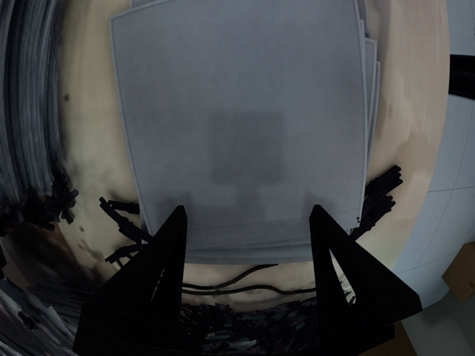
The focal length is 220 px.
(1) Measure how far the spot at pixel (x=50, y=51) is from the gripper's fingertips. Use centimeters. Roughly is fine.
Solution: Estimated at 17 cm.
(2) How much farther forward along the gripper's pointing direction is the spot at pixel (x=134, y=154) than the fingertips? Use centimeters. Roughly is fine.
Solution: 3 cm from the fingertips.
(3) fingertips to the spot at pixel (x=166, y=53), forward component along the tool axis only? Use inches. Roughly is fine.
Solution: 2 in or so.
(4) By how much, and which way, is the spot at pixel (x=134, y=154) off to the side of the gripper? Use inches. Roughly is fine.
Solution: Approximately 3 in to the left.
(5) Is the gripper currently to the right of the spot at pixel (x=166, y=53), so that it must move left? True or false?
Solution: True
